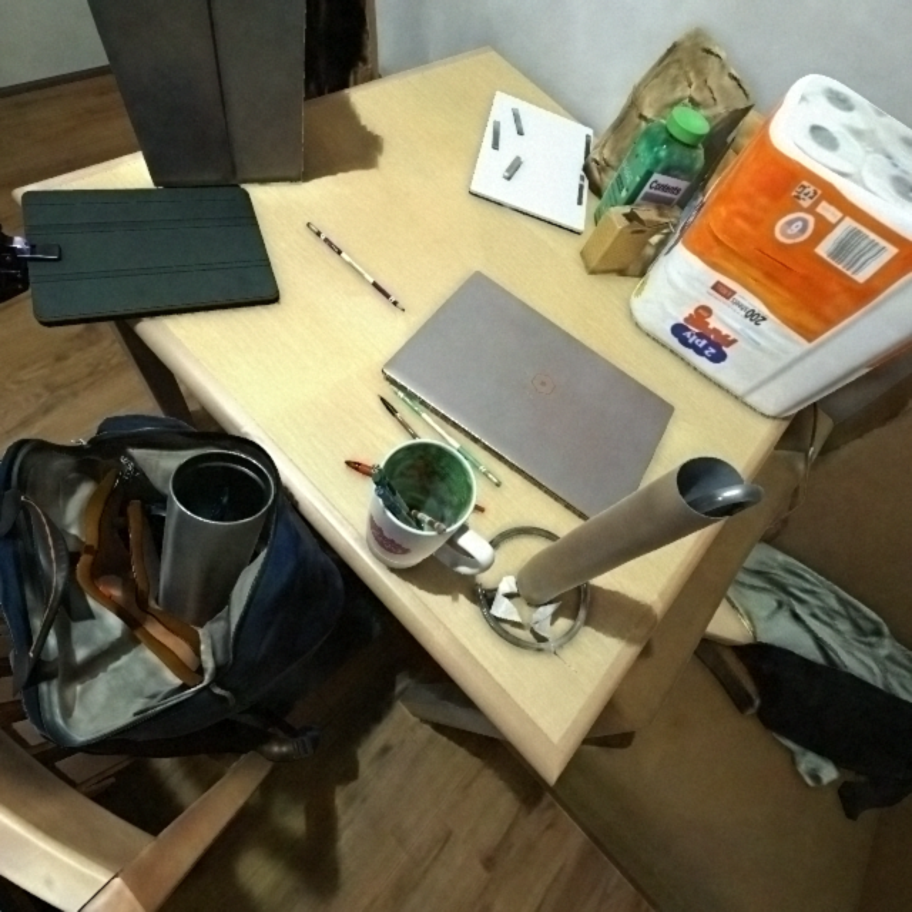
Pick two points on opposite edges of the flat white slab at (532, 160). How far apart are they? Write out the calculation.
Physical span ≈ 19.9 cm
Edges: (481, 142), (588, 181)
Apparent span = sqrt((588 - 481)^2 + (181 - 142)^2) = 114 px
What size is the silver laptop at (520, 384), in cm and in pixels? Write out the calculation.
Physical span ≈ 34.4 cm
Edges: (427, 319), (645, 473)
Apparent span = sqrt((645 - 427)^2 + (473 - 319)^2) = 267 px
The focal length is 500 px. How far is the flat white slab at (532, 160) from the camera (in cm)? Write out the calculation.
Depth = focal length * physical span / apparent span = 500 * 19.9 / 114 = 87.3 cm
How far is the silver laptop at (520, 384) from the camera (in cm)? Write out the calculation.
Depth = focal length * physical span / apparent span = 500 * 34.4 / 267 = 64.4 cm
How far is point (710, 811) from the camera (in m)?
0.799
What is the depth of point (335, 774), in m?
1.078
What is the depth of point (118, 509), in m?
0.561
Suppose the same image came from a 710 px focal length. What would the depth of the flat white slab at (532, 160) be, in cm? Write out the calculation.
Depth = focal length * physical span / apparent span = 710 * 19.9 / 114 = 123.9 cm
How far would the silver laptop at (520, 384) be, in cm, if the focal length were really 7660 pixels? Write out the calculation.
Depth = focal length * physical span / apparent span = 7660 * 34.4 / 267 = 986.9 cm
